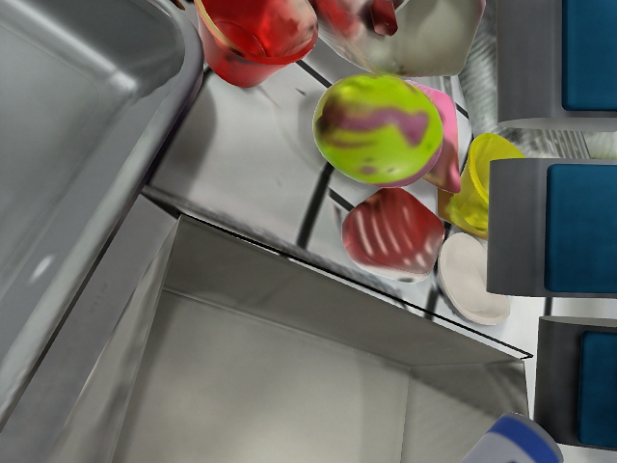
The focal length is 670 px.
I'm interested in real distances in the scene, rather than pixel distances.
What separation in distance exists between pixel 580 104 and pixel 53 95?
191 mm

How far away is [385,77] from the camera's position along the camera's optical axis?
28.0 cm

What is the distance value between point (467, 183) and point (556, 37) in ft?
0.661

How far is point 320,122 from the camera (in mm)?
280

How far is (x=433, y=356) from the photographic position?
0.843ft

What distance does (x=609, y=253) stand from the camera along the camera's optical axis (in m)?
0.113

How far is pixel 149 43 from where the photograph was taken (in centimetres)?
24.7

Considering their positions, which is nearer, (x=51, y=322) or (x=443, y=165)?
(x=51, y=322)

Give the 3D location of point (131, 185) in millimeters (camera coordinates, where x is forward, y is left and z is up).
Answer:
(206, 55, 14)

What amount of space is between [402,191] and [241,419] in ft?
0.442

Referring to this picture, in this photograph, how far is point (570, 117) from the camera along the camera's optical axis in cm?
11.0

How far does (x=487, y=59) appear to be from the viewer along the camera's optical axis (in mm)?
368

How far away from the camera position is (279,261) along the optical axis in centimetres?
21.0

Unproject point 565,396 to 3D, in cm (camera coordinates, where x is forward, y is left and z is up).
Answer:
(13.3, -5.1, -3.3)

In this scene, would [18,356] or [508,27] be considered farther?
[18,356]

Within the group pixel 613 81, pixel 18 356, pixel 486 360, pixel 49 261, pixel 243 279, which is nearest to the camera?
pixel 613 81

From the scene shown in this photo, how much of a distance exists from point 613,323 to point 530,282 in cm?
3.3
